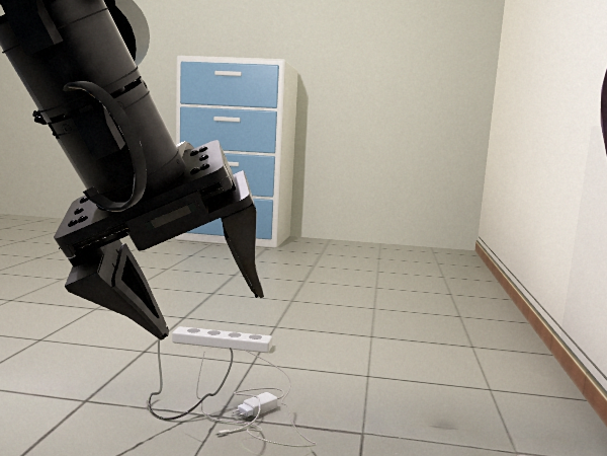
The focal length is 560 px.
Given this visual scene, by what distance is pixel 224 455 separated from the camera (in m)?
1.024

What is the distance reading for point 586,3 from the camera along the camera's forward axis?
1.664 metres

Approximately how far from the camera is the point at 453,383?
139.7cm

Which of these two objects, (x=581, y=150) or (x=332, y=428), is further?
(x=581, y=150)

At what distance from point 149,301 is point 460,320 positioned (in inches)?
66.90

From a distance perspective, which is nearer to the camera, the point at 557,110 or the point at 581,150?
the point at 581,150

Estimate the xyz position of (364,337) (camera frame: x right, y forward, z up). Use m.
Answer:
(0.187, 1.696, -0.336)

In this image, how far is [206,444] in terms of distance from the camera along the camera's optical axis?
1058 millimetres

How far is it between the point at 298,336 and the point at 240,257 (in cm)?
137.1

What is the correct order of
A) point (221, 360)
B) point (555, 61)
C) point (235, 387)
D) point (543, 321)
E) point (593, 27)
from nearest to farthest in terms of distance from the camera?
point (235, 387) → point (221, 360) → point (593, 27) → point (543, 321) → point (555, 61)

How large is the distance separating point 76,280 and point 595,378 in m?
1.342

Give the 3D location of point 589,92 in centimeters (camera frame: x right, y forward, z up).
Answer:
(79.2, 156.3, 37.3)

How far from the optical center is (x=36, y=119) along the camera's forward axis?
31.8 centimetres

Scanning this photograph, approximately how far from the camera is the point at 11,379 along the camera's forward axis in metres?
1.290

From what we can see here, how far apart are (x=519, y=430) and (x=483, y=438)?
0.100 metres

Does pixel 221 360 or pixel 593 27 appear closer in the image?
pixel 221 360

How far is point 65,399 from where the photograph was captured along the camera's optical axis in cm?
120.6

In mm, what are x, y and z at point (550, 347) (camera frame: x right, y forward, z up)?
(742, 1661, -357)

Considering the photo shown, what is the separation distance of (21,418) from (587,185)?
147.6 cm

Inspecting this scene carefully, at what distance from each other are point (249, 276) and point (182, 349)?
4.108ft

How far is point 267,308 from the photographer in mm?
1941

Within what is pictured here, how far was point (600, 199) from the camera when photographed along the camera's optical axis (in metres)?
1.403

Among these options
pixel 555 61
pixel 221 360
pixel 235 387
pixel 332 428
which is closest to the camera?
pixel 332 428
